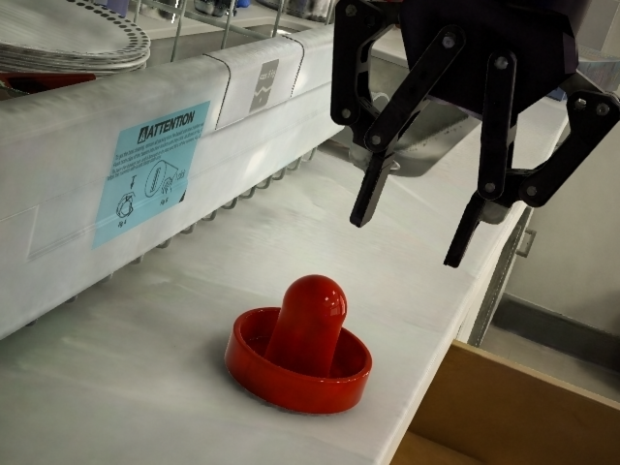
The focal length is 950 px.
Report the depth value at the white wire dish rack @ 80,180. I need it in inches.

15.8 inches

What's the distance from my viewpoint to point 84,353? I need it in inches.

18.1 inches

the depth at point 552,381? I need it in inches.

29.6 inches

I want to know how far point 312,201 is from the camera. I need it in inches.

30.4 inches

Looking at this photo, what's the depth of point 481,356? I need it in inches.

30.0 inches

